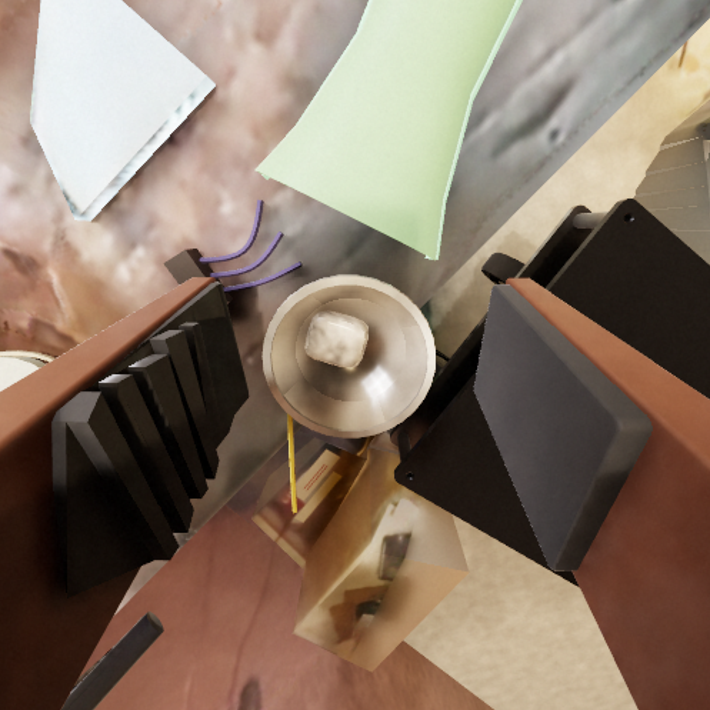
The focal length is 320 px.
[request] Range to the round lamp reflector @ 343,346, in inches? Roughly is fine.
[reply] I'd estimate 3 inches.
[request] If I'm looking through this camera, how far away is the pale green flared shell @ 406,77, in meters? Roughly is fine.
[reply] Somewhere near 0.05 meters.
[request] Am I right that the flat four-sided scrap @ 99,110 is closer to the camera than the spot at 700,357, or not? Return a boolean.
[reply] True
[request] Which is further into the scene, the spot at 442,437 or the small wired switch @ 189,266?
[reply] Probably the spot at 442,437.
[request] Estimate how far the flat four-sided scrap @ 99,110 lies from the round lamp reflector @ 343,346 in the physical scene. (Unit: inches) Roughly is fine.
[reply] Approximately 3 inches.
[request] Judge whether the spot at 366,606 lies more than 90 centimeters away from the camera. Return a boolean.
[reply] False
